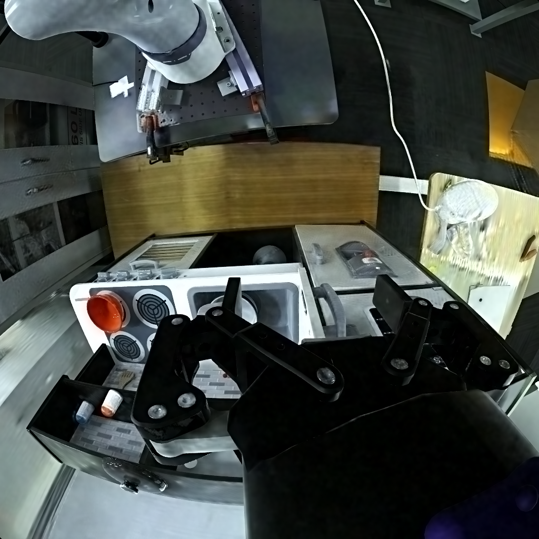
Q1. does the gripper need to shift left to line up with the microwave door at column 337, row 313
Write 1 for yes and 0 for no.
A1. 0

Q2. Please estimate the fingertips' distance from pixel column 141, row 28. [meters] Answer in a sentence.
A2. The distance separating pixel column 141, row 28 from the fingertips is 0.362 m.

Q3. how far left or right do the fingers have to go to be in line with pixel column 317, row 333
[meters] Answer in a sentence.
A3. In the left-right direction, pixel column 317, row 333 is displaced from the claw by 0.014 m right.

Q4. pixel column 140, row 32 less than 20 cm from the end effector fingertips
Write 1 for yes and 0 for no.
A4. 0

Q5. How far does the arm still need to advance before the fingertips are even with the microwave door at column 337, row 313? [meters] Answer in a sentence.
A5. The gripper's remaining advance to be level with the microwave door at column 337, row 313 is 0.051 m.

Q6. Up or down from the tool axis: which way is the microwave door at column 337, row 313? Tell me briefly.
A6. Shift down.

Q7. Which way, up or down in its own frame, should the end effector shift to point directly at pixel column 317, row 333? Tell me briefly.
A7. Move the gripper down.

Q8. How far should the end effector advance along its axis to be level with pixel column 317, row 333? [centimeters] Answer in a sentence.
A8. The gripper's remaining advance to be level with pixel column 317, row 333 is 1.0 cm.

